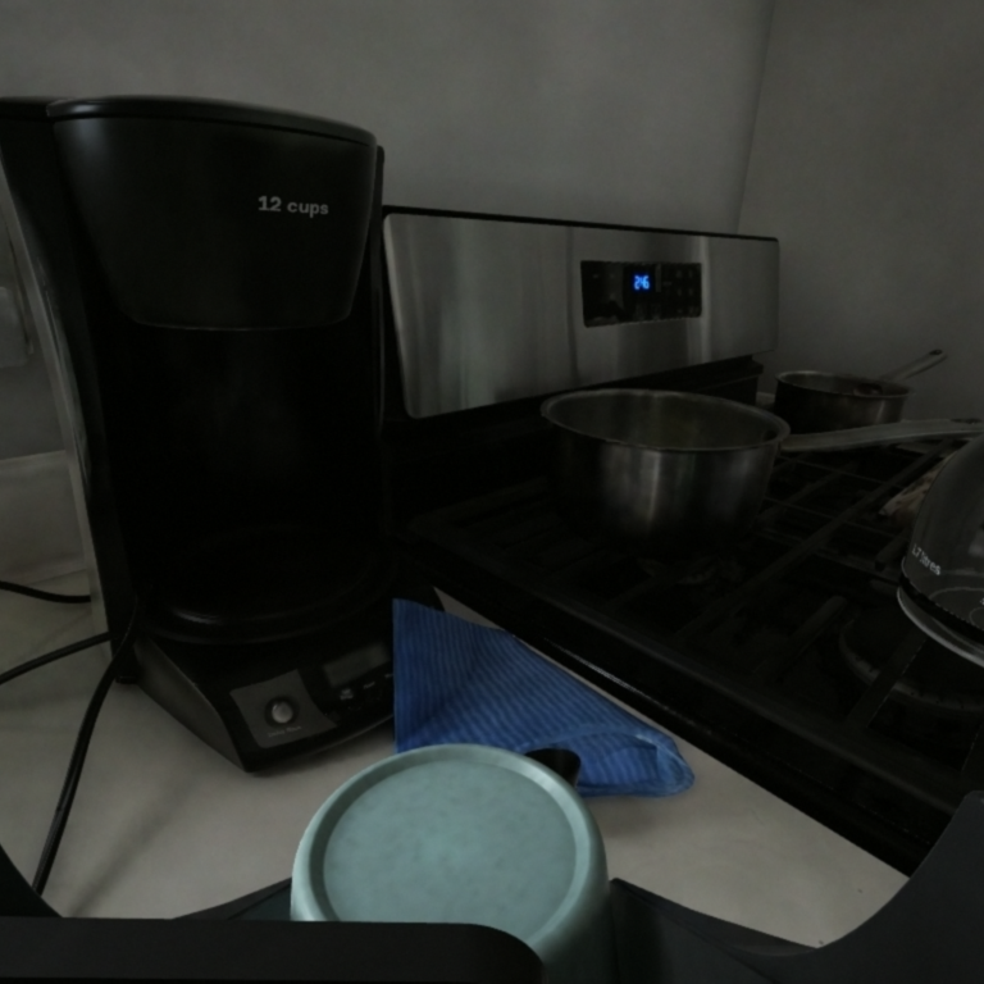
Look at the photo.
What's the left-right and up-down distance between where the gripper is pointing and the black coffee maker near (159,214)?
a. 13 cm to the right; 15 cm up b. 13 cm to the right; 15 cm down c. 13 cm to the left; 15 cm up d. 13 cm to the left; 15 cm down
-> c
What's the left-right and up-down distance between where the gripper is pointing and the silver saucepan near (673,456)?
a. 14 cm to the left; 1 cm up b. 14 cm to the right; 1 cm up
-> b
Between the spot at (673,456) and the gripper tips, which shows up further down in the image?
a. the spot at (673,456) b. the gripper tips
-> b
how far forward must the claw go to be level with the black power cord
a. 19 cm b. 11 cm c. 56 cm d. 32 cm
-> a
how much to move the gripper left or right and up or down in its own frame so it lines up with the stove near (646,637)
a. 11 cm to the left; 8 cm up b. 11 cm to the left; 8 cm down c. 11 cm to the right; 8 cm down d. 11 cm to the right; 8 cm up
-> c
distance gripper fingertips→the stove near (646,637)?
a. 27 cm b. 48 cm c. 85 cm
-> a
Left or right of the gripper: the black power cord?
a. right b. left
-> b
